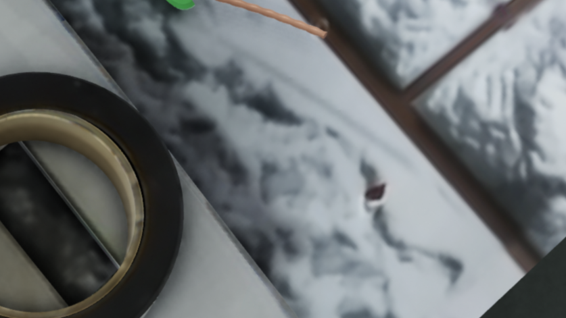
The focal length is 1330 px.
**Question:** Does the point at [59, 126] sit beyond the 20 cm mark from the camera? True or false?
**Answer:** True.

**Question:** The point at [9, 289] is how far from the point at [49, 146]?
**Answer:** 3.2 cm.

**Question:** Give the depth of the point at [42, 8] relative to the camera.
**Answer:** 28.9 cm.

**Question:** More than 60 cm between the camera and the point at [9, 289]? True or false?
**Answer:** False.

